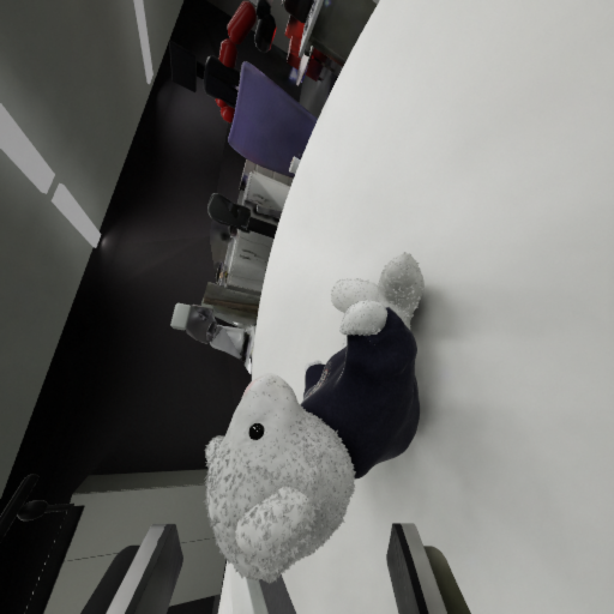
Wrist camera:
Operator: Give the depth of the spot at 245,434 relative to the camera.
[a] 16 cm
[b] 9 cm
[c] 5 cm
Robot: [a]
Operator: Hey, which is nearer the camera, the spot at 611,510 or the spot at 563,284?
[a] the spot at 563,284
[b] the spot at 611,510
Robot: [b]
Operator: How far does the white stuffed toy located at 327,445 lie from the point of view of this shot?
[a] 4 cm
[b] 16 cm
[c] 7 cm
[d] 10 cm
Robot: [b]
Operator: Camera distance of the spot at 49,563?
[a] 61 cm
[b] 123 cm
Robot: [a]
